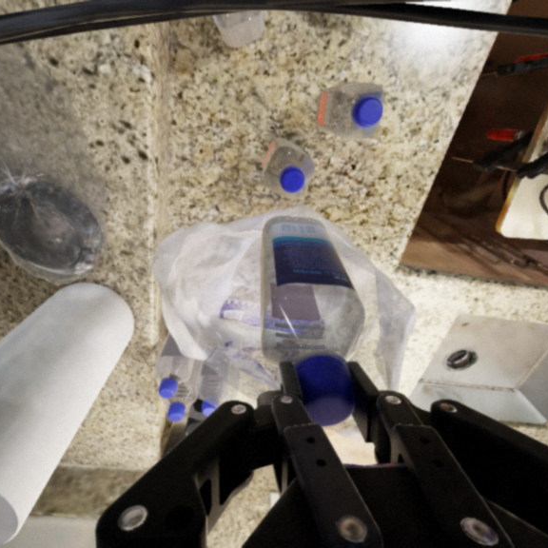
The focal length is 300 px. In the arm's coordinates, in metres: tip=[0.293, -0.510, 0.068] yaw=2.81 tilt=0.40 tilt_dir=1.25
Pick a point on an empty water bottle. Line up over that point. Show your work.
Empty water bottle: pixel (316, 306)
Where the gripper would land: (291, 257)
Gap right in the image ≈ 0.000 m
Gap up in the image ≈ 0.034 m (measured in the arm's xy plane; from this camera angle, the point appears below the landing spot)
Image right, in the arm's axes = (cos(yaw), sin(yaw)) = (cos(2.81), sin(2.81)) = (-0.946, 0.326)
Image up, in the arm's axes = (-sin(yaw), cos(yaw)) = (-0.326, -0.946)
Move = gap right × image right + gap up × image up = 0.000 × (-0.946, 0.326) + 0.034 × (-0.326, -0.946) = (-0.011, -0.032) m
Target = tip + move = (0.293, -0.510) + (-0.011, -0.032) = (0.282, -0.542) m
Distance to move = √((-0.011)² + (-0.032)²) = 0.034 m
Lined up already (within 0.02 m)? 0.034 ≥ 0.02, so no
